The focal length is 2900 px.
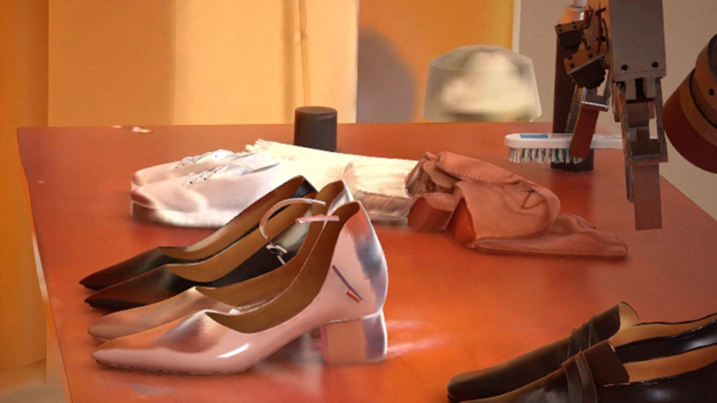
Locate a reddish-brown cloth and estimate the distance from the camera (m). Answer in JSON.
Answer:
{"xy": [472, 196], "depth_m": 3.026}

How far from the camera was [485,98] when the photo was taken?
4702 millimetres

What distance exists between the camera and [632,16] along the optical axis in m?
2.162

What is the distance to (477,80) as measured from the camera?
15.423ft

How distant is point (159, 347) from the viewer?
8.229 feet

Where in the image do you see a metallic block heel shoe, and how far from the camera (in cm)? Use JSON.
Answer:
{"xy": [353, 300], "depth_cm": 253.8}

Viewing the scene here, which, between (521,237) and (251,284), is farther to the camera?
(521,237)

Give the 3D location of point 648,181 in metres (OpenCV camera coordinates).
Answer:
(0.223, -0.015, 2.227)

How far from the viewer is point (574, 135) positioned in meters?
3.204

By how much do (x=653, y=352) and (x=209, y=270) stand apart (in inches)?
20.82

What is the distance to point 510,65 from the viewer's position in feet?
15.486

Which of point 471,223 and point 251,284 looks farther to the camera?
point 471,223

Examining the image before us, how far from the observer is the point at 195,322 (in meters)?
2.524

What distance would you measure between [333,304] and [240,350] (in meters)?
0.092

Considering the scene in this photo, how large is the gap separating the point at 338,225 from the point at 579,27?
69.0 centimetres

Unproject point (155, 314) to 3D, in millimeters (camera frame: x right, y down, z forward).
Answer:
(-181, 101, 2588)

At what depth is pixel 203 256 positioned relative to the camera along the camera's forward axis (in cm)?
281.9

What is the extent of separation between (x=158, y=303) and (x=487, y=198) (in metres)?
0.541

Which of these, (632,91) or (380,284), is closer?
(632,91)
